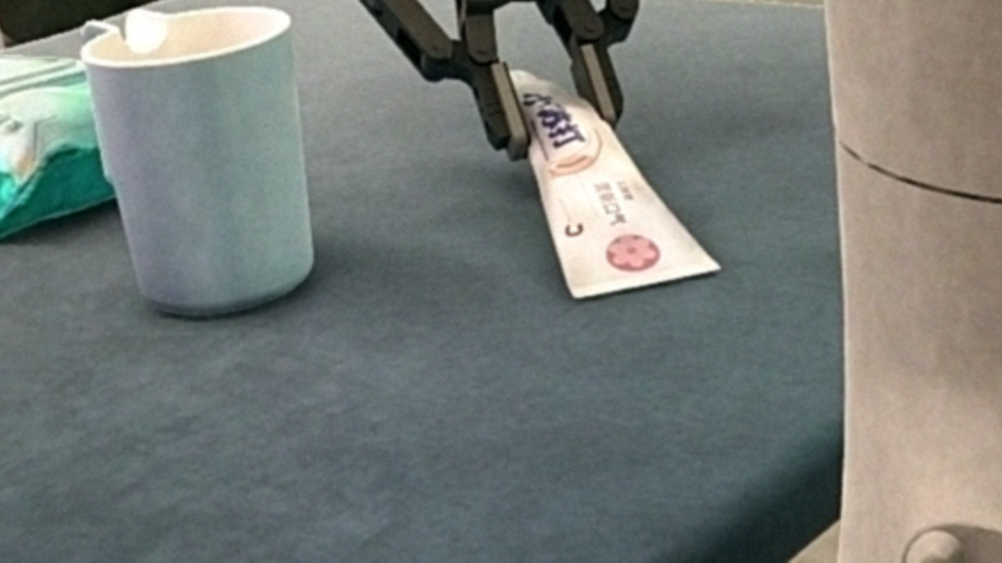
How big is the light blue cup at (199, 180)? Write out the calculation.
True size: about 12.3 cm
Edge pixels: (183, 12), (212, 313)
Apparent size = sqrt((212 - 183)^2 + (313 - 12)^2) = 302 px
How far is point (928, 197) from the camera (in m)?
0.312
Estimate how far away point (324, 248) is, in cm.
74.0
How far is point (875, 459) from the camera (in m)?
0.335
